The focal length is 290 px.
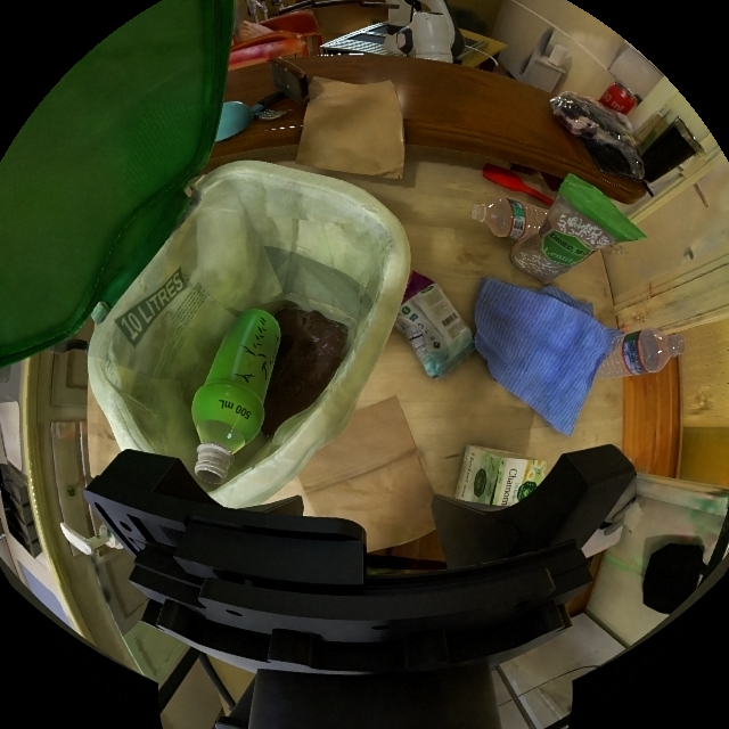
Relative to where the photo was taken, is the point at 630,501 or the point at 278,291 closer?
the point at 278,291

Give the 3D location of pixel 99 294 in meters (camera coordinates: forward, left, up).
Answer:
(0.162, 0.221, 0.058)

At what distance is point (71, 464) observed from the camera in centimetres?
54.1

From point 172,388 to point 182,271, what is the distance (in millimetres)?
109

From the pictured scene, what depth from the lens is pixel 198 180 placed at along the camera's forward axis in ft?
0.562

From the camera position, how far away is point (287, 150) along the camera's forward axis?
0.491 metres

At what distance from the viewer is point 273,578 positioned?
30 mm

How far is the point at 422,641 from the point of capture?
0.086 feet

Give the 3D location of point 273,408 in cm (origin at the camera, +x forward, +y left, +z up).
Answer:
(34.0, 11.2, -5.4)

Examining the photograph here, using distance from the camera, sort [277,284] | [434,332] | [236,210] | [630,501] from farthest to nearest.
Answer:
1. [630,501]
2. [434,332]
3. [277,284]
4. [236,210]

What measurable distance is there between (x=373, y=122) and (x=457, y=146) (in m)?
0.124

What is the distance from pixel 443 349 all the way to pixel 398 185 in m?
0.309

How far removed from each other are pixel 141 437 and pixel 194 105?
0.809 ft

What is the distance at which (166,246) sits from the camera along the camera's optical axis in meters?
0.171

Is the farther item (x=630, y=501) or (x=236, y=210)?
(x=630, y=501)

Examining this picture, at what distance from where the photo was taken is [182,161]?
15.5cm

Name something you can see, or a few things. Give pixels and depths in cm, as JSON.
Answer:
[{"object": "brown paper", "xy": [336, 109], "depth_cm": 27.2}, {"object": "blue striped cloth", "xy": [548, 345], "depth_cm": 37.2}]

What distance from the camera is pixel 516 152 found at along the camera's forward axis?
0.972ft
